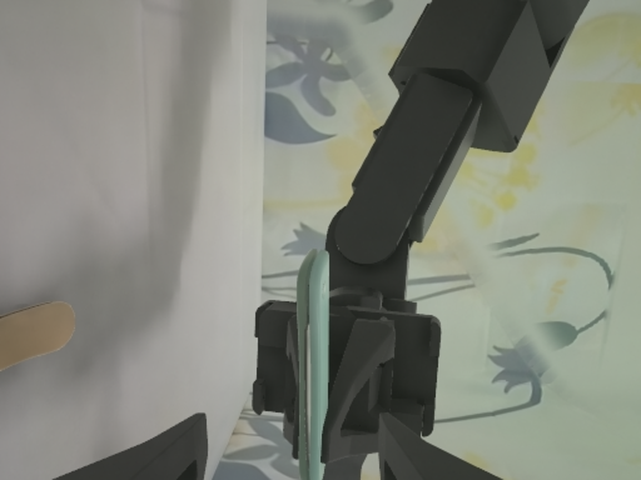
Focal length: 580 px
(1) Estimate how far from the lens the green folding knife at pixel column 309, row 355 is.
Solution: about 21.2 centimeters
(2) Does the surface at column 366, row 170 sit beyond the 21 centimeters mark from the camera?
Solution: yes
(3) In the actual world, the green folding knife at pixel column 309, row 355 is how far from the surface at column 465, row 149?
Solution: about 28.4 centimeters
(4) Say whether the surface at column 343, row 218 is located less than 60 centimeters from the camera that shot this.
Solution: yes
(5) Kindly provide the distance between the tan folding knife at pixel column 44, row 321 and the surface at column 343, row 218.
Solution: about 20.8 centimeters
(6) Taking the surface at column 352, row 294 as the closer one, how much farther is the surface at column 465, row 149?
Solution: about 9.9 centimeters
